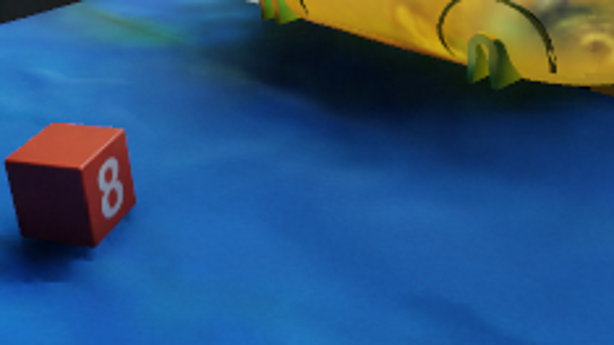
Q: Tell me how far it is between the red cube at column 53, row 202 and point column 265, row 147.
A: 93 mm
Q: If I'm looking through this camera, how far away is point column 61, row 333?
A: 241 mm
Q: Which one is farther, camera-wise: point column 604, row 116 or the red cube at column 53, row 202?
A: point column 604, row 116
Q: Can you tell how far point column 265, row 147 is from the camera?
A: 335 mm
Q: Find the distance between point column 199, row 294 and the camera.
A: 255 mm
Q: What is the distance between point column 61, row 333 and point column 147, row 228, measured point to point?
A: 57 mm
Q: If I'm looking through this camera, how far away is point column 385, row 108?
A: 363 mm
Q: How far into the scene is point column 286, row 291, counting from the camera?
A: 254 mm
